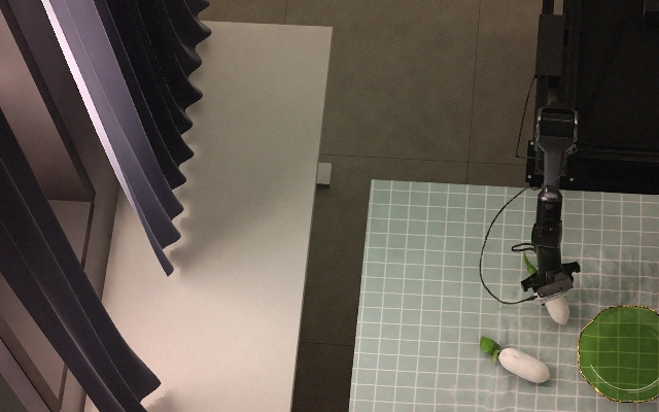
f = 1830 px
**What's the straight distance from the white radish at pixel <538, 373> over to the point at <202, 386>?**
around 81 cm

**How long would a straight line from the point at <313, 90> to the point at <83, 97> be?**
around 111 cm

**Please report the distance between the lens and the white radish at pixel <538, 373>.**
around 429 cm

**What depth does the camera see the point at <313, 90> at?**
around 473 cm

**Which is closer to where the photo was taken from, the point at <246, 28> or the point at <43, 325>?**
the point at <43, 325>

**Roughly how far is the point at <130, 197> from the point at <43, 325> in the actual scene?**
around 71 cm

**Let me know whether the point at <130, 197> is farther from the camera than 900 cm.**
no

**From where this photo was taken, how far away is the point at <202, 386>?**
around 441 cm

